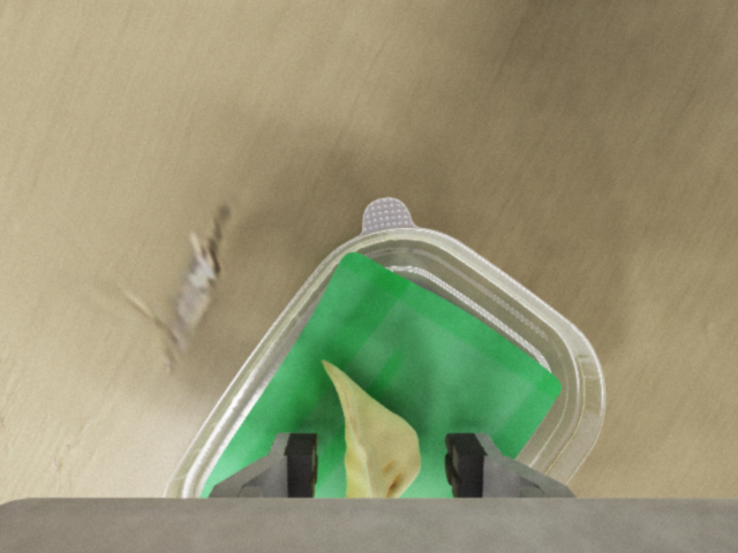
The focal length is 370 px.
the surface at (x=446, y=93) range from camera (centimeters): 13.8
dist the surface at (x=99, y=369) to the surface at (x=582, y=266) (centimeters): 19.4
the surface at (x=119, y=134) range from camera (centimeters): 13.4
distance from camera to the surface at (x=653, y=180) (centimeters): 14.4
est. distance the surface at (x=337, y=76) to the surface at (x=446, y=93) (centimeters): 4.1
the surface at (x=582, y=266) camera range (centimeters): 14.6
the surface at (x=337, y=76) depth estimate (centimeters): 13.5
